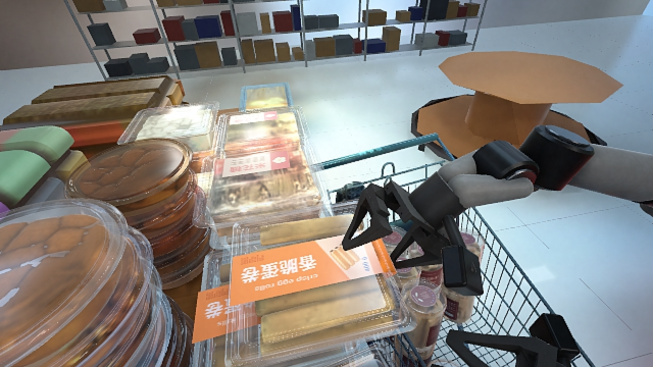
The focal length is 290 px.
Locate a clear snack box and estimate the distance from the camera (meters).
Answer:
(273, 184), 0.509 meters

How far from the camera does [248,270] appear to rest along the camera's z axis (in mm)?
376

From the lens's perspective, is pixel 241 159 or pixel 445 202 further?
pixel 241 159

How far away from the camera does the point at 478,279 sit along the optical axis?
0.941 feet

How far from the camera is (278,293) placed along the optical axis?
350 mm

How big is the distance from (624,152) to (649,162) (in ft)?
0.10

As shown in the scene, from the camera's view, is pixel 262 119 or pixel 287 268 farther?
pixel 262 119

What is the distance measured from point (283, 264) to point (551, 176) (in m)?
0.34

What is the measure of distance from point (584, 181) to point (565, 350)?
18.7 centimetres

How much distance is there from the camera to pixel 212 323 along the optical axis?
1.250 feet

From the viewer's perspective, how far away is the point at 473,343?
0.917 feet

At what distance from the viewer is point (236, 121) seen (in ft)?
2.40

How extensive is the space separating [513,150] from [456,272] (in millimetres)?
157

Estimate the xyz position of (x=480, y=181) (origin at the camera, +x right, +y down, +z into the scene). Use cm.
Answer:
(16.8, -0.2, 31.5)

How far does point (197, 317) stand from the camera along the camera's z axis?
0.39 metres

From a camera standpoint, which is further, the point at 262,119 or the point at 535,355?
the point at 262,119

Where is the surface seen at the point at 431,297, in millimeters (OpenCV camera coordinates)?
(273, 296, 748)

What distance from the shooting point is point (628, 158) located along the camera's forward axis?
0.33m
